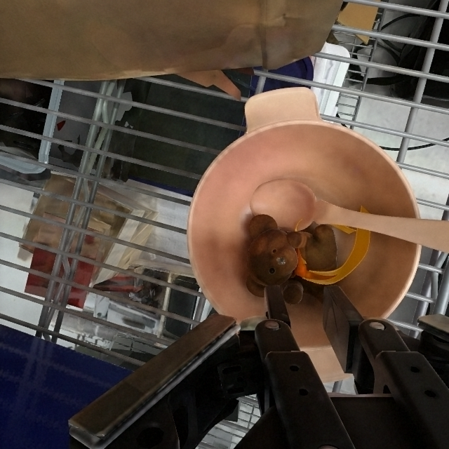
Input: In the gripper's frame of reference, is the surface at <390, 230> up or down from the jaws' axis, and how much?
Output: Move 3.3 centimetres up.
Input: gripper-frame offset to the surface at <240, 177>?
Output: Move the gripper 2.9 centimetres to the left, 5.6 centimetres up and 6.7 centimetres forward.
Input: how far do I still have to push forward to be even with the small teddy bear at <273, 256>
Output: 3.8 centimetres forward.
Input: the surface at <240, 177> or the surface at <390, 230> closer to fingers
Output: The surface at <390, 230> is closer.
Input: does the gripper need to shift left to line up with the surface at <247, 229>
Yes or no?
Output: yes
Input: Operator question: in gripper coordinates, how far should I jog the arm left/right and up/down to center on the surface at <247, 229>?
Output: The sideways and vertical offset from the gripper's axis to the surface at <247, 229> is 2.4 centimetres to the left and 2.1 centimetres up.
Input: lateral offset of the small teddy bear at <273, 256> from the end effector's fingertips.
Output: Around 1.0 centimetres to the left.
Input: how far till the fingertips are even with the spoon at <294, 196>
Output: The spoon at <294, 196>: 6.8 centimetres.
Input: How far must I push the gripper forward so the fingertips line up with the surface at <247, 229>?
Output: 7.2 centimetres ahead.
